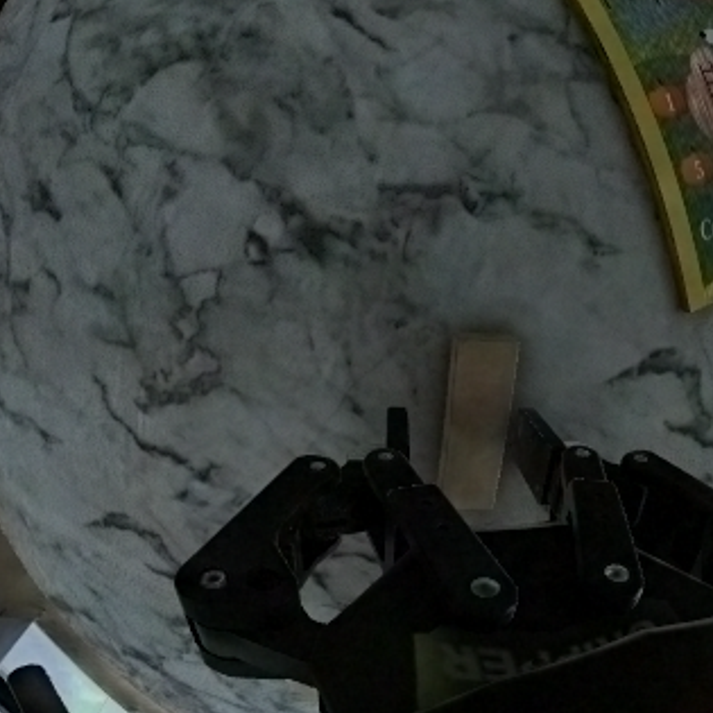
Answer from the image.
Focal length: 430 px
1. Judging from the image, how far is the wooden block at (480, 415) from point (322, 275)? Tell me briefly.
Between the wooden block at (480, 415) and point (322, 275), the distance is 0.083 m.
2. Point (682, 521) or the wooden block at (480, 415), which one's closer? Tell me briefly.
Depth-wise, of the wooden block at (480, 415) and point (682, 521), the nearer is point (682, 521).
3. Determine the distance from point (671, 93) to point (510, 186). Tell me briefly.
Between point (671, 93) and point (510, 186), the distance is 0.091 m.
4. What's the distance to point (510, 186) from the camera position? Tell me briefly.
Along the camera's viewing axis, point (510, 186) is 0.154 m out.
